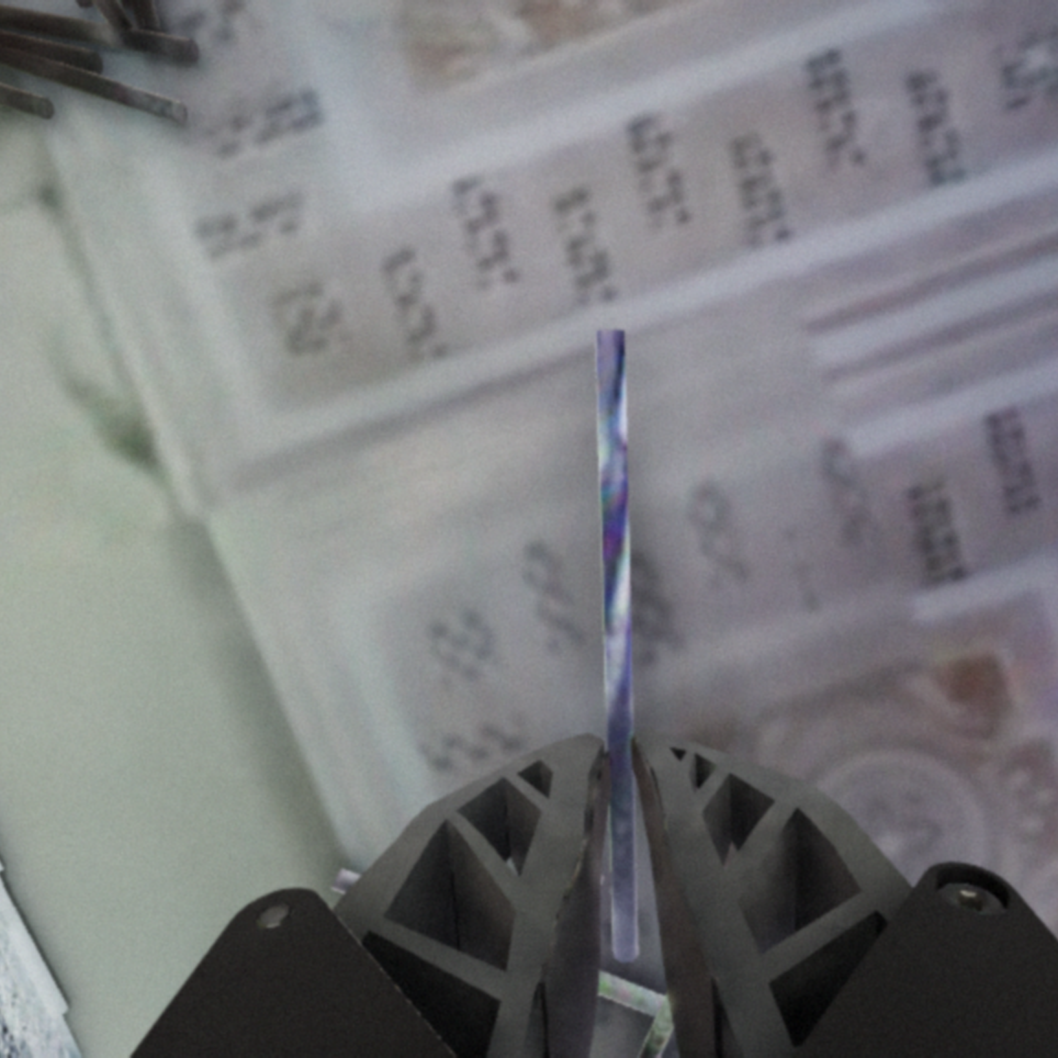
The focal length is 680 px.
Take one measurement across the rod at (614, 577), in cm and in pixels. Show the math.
Actual size ≈ 11.2 cm
Endpoints: (609, 329), (623, 962)
Size in pixels = sqrt((623 - 609)^2 + (962 - 329)^2) = 633 px
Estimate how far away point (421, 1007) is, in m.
0.062
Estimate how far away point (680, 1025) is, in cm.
6.8
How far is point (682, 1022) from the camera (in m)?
0.067
